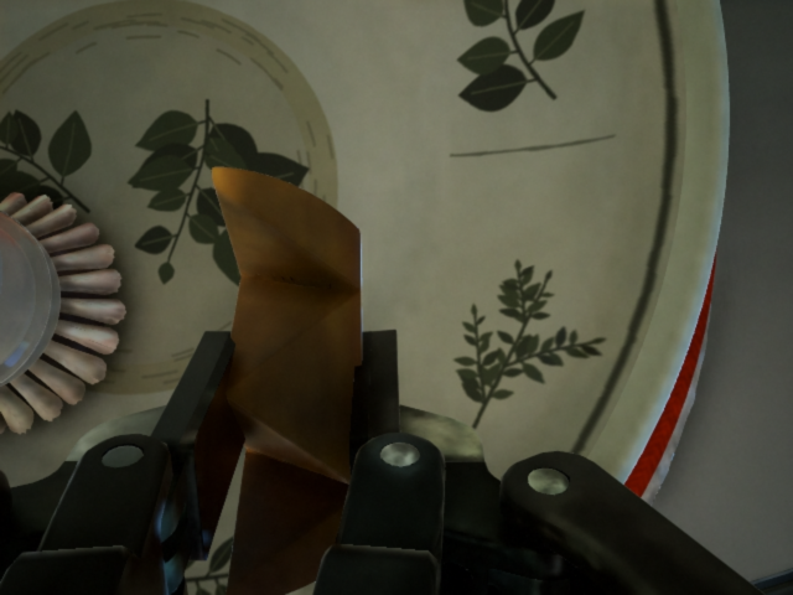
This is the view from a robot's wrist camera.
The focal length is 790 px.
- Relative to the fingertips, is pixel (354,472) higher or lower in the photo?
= lower
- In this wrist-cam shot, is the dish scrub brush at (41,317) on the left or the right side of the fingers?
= left
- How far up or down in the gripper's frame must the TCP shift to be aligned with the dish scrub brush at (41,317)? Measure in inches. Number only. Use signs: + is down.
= 0.6
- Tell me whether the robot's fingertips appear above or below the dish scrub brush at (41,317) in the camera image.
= below
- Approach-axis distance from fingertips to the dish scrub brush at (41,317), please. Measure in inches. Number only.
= 2.2
